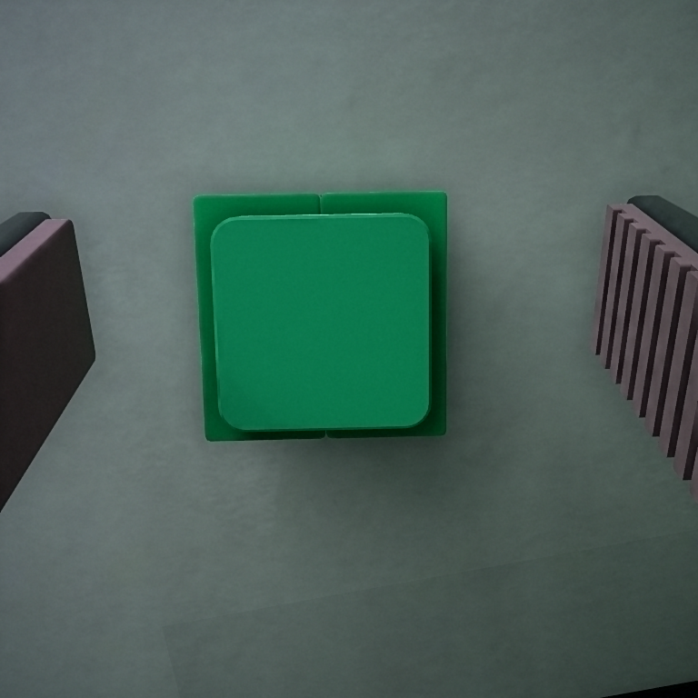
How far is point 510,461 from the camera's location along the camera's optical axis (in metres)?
0.146

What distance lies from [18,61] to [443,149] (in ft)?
0.237

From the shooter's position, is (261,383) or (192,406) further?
(192,406)

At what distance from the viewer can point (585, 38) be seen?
0.436 feet

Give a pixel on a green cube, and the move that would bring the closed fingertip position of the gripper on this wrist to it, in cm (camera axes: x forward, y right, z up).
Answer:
(281, 279), offset (-1.2, -0.7, -0.3)

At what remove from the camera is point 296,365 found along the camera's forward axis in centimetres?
9.8

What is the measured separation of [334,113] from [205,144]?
0.89 inches

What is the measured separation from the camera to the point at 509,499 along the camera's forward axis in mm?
147

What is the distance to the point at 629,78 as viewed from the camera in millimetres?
134

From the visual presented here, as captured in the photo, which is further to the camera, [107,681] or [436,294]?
[107,681]

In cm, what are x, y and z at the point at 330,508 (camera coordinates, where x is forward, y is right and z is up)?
(14.7, -0.3, -2.9)

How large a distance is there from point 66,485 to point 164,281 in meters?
0.042

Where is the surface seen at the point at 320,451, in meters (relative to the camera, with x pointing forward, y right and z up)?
(0.145, -0.005, -0.019)

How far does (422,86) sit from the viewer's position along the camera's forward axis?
13.4 centimetres

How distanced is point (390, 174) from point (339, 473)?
54 millimetres

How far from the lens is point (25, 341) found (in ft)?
0.269

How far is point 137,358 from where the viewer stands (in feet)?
0.463
